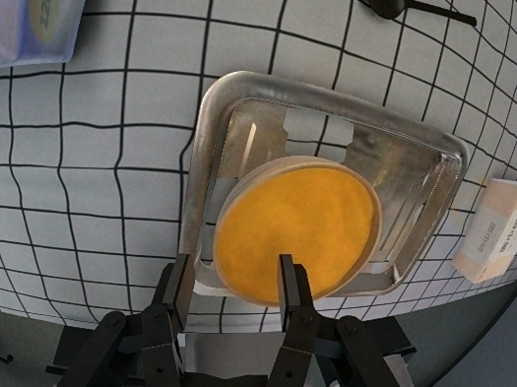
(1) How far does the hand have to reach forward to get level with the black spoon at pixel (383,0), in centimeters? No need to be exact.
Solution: The black spoon at pixel (383,0): 10 cm.
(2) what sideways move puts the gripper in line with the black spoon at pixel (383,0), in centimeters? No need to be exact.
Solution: Best guess: 10 cm to the right.
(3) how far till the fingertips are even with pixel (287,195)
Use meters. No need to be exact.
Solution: 0.03 m ahead.
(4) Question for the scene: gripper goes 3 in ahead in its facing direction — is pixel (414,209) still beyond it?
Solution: yes
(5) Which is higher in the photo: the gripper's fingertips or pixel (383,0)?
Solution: In the photo, pixel (383,0) appears higher than the gripper's fingertips.
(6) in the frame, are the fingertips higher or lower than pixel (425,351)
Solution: In the frame, the fingertips appear higher than pixel (425,351).
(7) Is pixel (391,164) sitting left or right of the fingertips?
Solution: Pretty sure it's right.
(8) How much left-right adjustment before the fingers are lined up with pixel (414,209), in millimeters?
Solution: Should be 174 mm to the right.
